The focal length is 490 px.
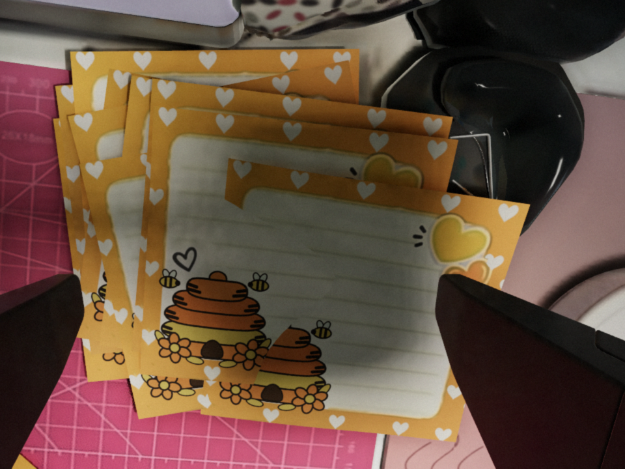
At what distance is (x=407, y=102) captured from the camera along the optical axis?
17.1 centimetres

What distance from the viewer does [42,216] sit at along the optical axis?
0.558 ft

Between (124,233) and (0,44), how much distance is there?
7.8 cm

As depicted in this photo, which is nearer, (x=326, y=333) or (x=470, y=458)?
(x=326, y=333)

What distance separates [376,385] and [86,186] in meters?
0.12

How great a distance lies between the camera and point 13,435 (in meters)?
0.08

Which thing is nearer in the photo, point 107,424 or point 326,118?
point 326,118

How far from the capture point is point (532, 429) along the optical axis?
7.6cm

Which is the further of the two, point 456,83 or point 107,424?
point 107,424

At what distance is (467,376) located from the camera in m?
0.09

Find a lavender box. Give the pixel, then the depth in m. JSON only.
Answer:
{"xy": [152, 31], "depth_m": 0.159}

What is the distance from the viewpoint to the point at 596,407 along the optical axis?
0.06 metres

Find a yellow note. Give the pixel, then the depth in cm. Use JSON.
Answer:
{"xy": [385, 375], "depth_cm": 18.1}

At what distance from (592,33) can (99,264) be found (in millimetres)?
181

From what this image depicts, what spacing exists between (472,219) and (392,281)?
0.109 feet

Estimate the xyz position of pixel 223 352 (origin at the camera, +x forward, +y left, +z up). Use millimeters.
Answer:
(175, 32, -42)

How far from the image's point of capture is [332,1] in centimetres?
14.4

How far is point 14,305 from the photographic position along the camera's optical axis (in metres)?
0.08

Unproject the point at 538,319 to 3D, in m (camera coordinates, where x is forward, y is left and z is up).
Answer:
(0.080, -0.035, -0.013)
